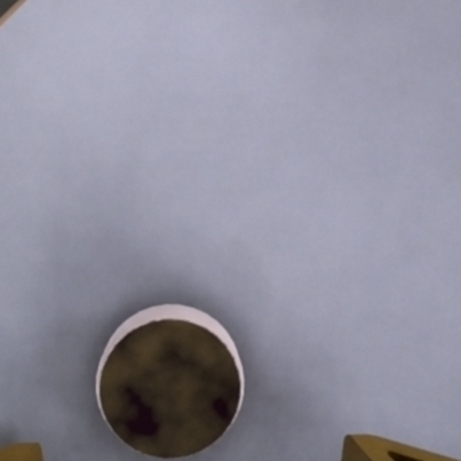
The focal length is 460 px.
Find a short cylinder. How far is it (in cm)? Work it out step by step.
Pixel: (187, 398)
Endpoints: (169, 304), (169, 458)
Span in the image = 458 - 304 = 154 px
Physical span ≈ 3.6 cm
Depth = focal length × physical span / span in the image = 460 × 3.6 / 154 = 10.8 cm
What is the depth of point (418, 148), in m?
0.122
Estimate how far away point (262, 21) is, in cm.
11.9
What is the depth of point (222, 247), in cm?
12.1
